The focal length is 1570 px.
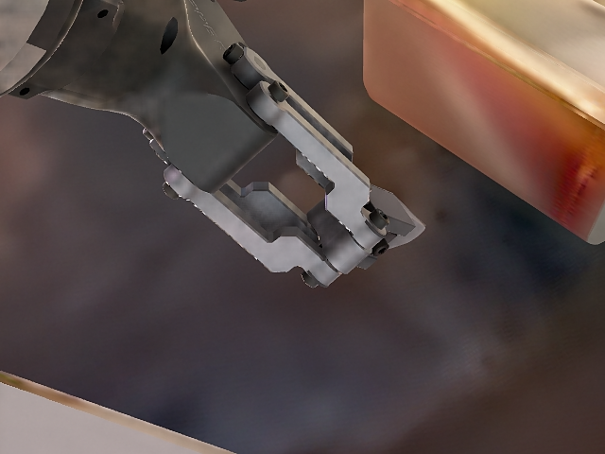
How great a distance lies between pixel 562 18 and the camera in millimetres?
587

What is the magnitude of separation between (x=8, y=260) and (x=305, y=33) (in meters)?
0.17

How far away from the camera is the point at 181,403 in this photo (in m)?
0.62

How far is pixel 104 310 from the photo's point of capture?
638 millimetres

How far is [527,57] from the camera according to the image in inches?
22.73

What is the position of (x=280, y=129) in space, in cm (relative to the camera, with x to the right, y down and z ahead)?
(-0.6, -2.5, 40.2)

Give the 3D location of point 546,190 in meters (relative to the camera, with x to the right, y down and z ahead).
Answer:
(0.102, -0.015, 0.652)

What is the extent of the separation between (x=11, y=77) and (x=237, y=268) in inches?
12.61

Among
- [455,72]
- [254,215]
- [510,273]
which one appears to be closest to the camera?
[254,215]

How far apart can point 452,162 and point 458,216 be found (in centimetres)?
2.6

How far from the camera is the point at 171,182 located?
0.41 metres

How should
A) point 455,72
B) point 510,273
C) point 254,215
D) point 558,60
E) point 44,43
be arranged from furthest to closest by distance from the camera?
point 510,273 > point 455,72 > point 558,60 > point 254,215 > point 44,43

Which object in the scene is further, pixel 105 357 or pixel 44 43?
pixel 105 357

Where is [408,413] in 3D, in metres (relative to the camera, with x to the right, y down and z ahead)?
(0.043, 0.075, 0.632)

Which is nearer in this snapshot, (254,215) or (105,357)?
(254,215)

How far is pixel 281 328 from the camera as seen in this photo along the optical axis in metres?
0.64

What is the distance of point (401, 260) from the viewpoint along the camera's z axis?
662mm

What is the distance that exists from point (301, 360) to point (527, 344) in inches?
3.74

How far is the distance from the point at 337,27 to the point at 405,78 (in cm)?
7.1

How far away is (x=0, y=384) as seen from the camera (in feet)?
1.80

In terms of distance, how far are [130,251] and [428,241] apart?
12.6 centimetres

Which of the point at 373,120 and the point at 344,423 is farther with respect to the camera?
the point at 373,120

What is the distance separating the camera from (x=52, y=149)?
669 millimetres
